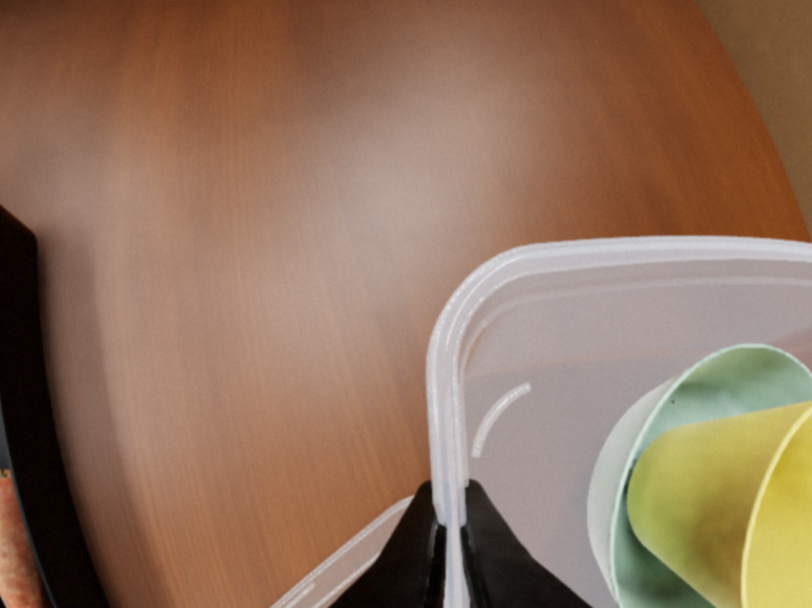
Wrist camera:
Q: To center the yellow cup on the gripper's axis, what sideways and vertical motion is required? A rough figure will do.
A: Move 0.14 m to the right and 0.04 m down.
